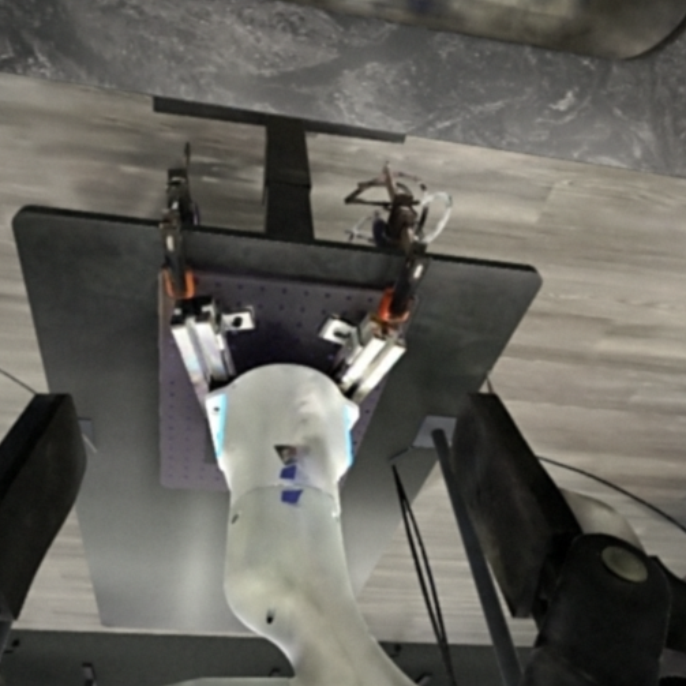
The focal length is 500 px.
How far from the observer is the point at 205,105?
107.9cm

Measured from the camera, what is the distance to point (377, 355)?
0.608m

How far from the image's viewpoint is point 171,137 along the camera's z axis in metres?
1.236

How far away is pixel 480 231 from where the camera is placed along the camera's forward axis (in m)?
1.558

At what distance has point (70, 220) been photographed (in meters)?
0.489

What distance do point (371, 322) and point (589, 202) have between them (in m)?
1.225

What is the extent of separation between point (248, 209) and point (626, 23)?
1.089 meters

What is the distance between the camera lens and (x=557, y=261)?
5.485ft

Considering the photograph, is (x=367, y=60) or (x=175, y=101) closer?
(x=367, y=60)

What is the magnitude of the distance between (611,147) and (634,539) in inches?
19.03

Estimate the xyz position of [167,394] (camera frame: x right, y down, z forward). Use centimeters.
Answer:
(-24.5, 7.0, 67.3)

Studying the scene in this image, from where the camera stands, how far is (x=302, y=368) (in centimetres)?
56.6

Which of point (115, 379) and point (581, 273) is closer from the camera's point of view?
point (115, 379)

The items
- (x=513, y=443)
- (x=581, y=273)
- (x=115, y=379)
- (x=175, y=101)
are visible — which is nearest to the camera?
(x=513, y=443)

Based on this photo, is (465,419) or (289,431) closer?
(465,419)

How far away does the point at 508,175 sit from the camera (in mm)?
1440

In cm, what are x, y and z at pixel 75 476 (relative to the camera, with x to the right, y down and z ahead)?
(-5.9, 2.9, 10.5)

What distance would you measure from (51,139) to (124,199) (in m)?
0.237

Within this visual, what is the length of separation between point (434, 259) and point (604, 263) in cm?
134.7

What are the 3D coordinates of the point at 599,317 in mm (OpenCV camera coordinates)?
(881, -101, 1865)

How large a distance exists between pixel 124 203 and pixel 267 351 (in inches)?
38.54

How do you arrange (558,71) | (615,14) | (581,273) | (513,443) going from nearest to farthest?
(513,443), (558,71), (615,14), (581,273)

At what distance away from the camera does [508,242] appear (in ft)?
5.243
